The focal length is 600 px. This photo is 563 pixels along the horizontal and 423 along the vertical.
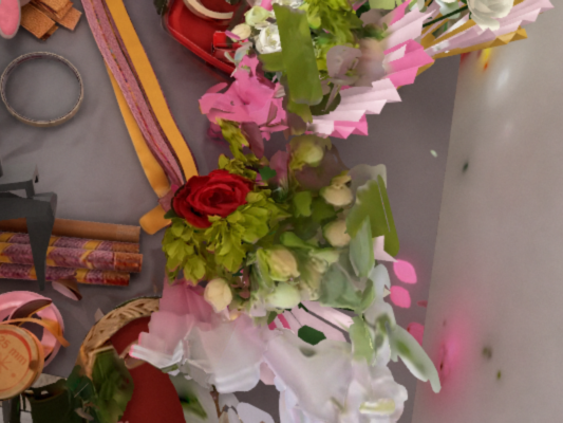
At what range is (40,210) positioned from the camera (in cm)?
45.7

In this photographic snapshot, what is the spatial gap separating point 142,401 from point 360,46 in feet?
1.246

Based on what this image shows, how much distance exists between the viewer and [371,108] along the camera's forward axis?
0.455 m

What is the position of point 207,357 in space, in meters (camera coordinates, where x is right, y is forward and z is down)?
(-0.055, 0.441, 0.108)

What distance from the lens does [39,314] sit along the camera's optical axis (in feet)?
1.770

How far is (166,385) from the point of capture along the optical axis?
574 millimetres

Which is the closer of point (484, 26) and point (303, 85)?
point (303, 85)

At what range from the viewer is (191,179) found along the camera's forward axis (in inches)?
19.85

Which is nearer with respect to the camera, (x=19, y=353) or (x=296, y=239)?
(x=296, y=239)

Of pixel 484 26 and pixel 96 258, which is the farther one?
pixel 96 258

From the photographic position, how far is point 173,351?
1.486ft

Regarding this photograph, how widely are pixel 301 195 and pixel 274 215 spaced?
0.092 ft

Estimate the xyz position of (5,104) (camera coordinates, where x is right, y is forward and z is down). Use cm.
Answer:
(-28.1, 61.1, -10.9)

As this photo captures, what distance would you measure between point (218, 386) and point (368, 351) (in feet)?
0.363

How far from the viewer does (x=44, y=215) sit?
458 mm

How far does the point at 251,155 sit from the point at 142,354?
0.585 feet

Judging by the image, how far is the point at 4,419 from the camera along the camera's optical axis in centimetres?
56.8
